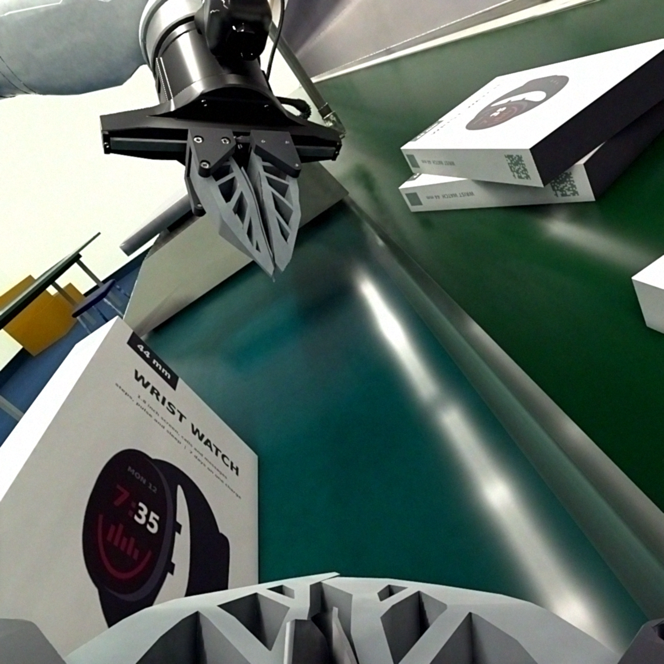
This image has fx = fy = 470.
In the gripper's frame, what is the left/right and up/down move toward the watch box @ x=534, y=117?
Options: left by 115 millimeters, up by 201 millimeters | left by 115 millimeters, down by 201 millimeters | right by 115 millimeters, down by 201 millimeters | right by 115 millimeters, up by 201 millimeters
right by 115 millimeters, up by 201 millimeters
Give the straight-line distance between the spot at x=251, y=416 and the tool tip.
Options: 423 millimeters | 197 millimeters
197 millimeters
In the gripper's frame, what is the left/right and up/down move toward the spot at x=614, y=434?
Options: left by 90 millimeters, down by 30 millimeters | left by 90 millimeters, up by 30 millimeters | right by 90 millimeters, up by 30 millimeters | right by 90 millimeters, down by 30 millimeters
right by 90 millimeters, up by 30 millimeters
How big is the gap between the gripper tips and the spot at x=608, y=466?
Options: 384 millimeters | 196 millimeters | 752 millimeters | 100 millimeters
100 millimeters
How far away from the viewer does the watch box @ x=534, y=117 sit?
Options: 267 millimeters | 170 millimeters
267 millimeters
